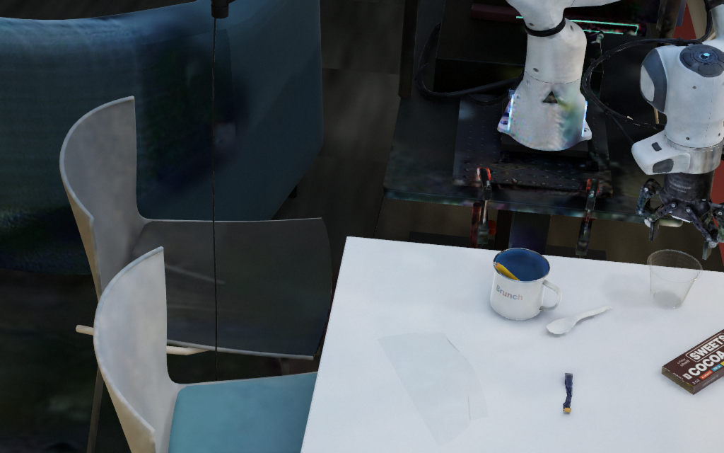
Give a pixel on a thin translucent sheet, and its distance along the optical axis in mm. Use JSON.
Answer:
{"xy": [438, 367], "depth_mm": 1894}

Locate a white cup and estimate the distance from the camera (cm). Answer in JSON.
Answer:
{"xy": [526, 302], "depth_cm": 198.0}

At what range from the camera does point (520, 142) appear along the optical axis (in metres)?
2.298

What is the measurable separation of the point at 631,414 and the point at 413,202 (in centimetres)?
180.2

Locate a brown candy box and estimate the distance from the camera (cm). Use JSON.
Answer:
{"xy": [699, 361], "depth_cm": 190.4}

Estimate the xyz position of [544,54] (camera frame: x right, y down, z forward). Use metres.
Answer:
(0.345, -0.325, 2.187)

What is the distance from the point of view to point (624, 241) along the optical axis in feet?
11.293

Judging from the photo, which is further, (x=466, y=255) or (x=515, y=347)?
(x=466, y=255)

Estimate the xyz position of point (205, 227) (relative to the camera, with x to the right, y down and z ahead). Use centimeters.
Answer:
(-35.8, 0.2, 265.1)

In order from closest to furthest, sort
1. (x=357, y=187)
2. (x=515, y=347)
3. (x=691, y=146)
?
(x=691, y=146) < (x=515, y=347) < (x=357, y=187)

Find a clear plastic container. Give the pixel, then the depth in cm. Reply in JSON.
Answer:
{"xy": [676, 276], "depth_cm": 207.3}

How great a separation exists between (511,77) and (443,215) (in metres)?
1.056

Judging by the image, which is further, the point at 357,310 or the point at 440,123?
the point at 440,123

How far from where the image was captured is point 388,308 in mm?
2018

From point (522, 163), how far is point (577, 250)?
0.690 ft

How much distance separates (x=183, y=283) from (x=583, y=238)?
0.866 m

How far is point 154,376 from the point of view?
6.911ft

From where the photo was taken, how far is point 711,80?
166.7 cm

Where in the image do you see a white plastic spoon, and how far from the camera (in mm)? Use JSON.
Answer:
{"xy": [564, 326], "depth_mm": 1990}

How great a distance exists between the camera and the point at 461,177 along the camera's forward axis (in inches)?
88.65

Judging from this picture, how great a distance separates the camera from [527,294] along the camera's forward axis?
197.1 centimetres

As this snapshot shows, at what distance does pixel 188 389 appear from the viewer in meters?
2.205
